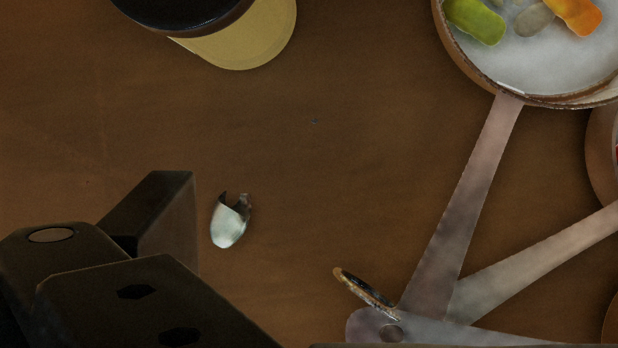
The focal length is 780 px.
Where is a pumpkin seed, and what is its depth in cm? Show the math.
Location: (536, 21)
Edges: (517, 34), (547, 6)
Size in pixels = sqrt((547 - 517)^2 + (34 - 6)^2) = 41 px
Actual size ≈ 1.4 cm
Depth = focal length * actual size / size in pixels = 780 * 1.4 / 41 = 26.6 cm
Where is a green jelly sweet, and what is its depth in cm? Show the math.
Location: (481, 29)
Edges: (444, 0), (503, 35)
Size in pixels = sqrt((503 - 444)^2 + (35 - 0)^2) = 69 px
Actual size ≈ 2.4 cm
Depth = focal length * actual size / size in pixels = 780 * 2.4 / 69 = 27.1 cm
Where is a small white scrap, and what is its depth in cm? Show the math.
Location: (226, 223)
Edges: (211, 214), (247, 223)
Size in pixels = sqrt((247 - 211)^2 + (223 - 214)^2) = 37 px
Actual size ≈ 1.4 cm
Depth = focal length * actual size / size in pixels = 780 * 1.4 / 37 = 29.5 cm
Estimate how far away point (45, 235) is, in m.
0.083
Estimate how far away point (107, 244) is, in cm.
8.1
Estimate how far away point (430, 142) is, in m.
0.277
